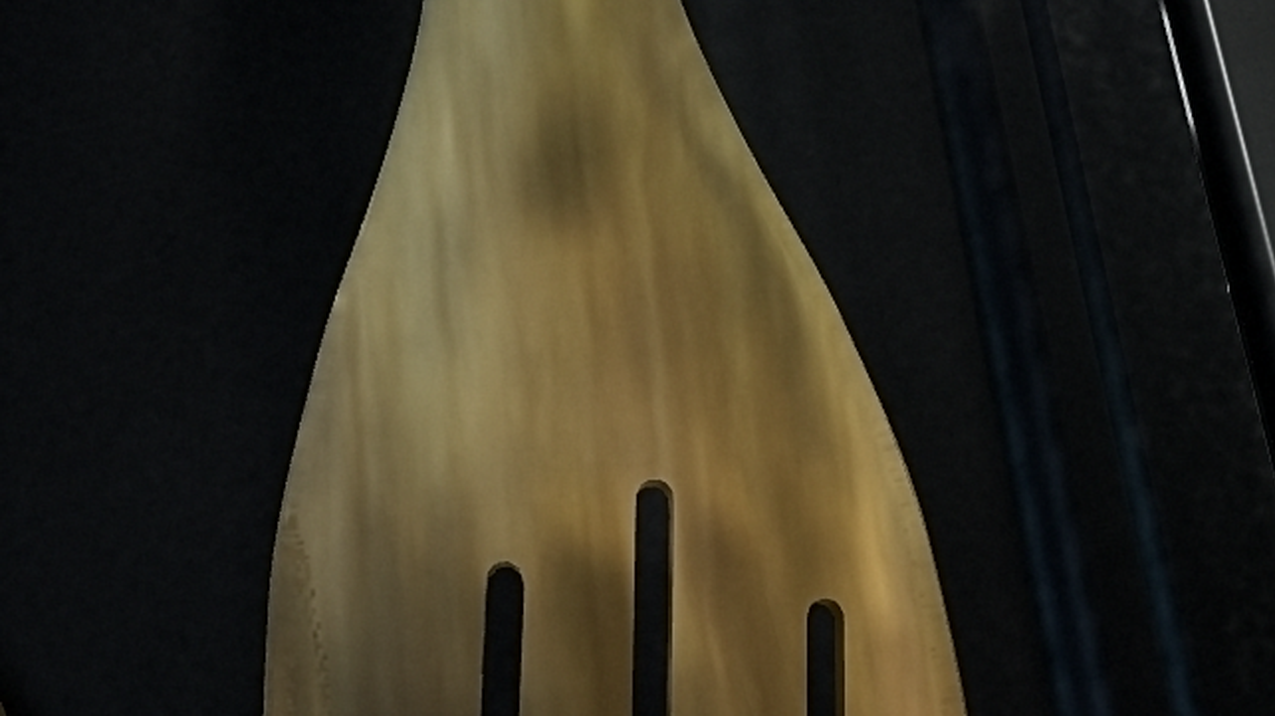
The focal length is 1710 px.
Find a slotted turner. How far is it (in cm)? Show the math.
Location: (677, 314)
Opposite edges: (289, 466), (906, 466)
Apparent span = 906 - 289 = 617 px
Physical span ≈ 4.9 cm
Distance = focal length * physical span / apparent span = 1710 * 4.9 / 617 = 13.6 cm
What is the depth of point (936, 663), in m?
0.138
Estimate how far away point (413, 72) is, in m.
0.141
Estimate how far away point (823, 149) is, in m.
0.234
